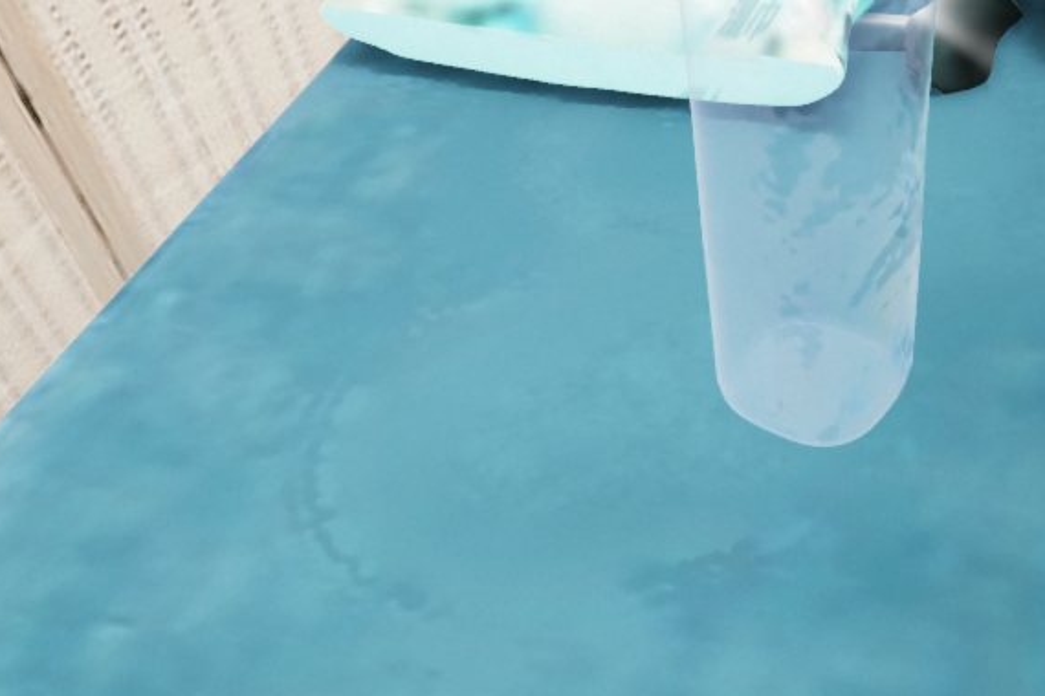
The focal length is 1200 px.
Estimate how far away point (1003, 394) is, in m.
0.324
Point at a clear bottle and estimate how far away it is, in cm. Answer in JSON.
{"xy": [827, 105], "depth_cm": 24.0}
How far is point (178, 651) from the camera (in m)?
0.304
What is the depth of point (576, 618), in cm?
29.5
